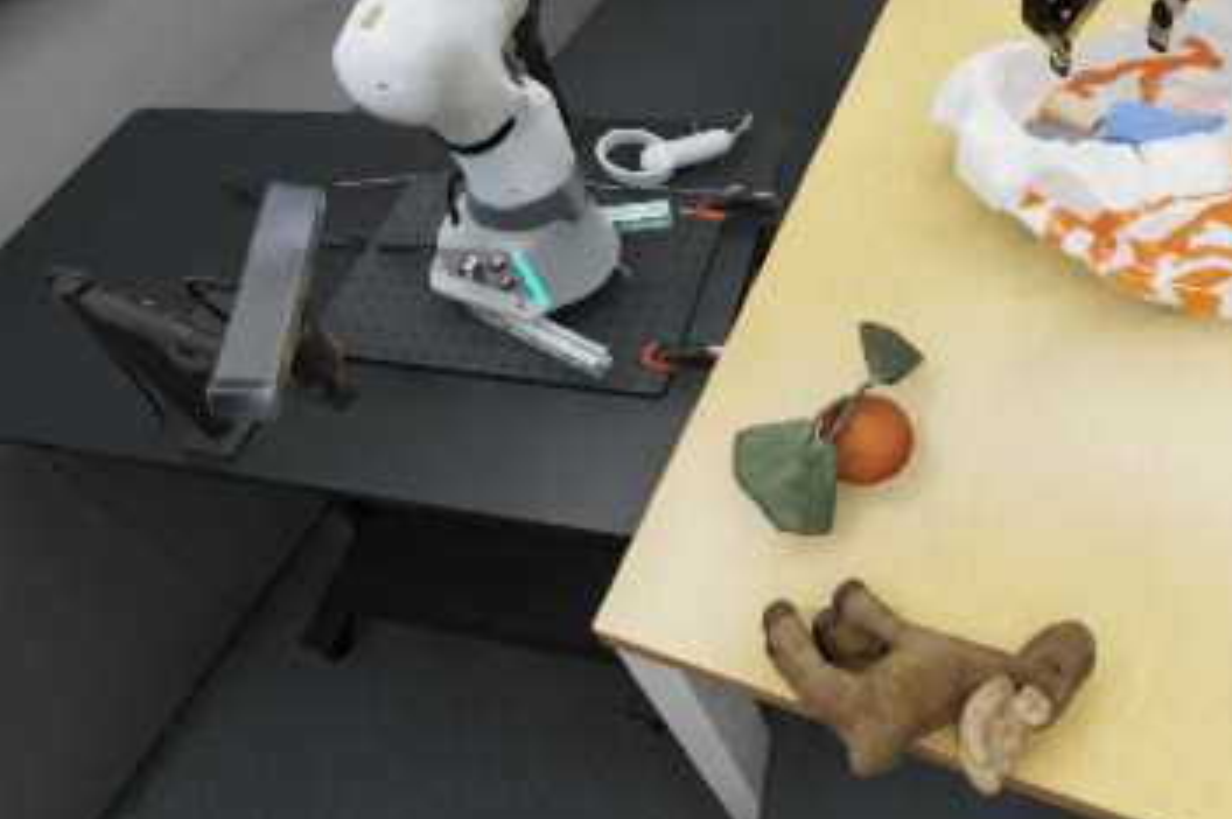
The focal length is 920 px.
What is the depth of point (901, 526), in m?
0.736
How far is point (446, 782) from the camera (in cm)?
162.2
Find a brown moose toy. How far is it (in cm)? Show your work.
Location: (1002, 687)
Endpoints: (770, 660), (1059, 716)
Apparent size = √((1059 - 770)² + (716 - 660)²) = 294 px
Real size ≈ 19.5 cm
Distance = focal length × real size / apparent size = 920 × 19.5 / 294 = 61.0 cm
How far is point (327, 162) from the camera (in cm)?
134.8
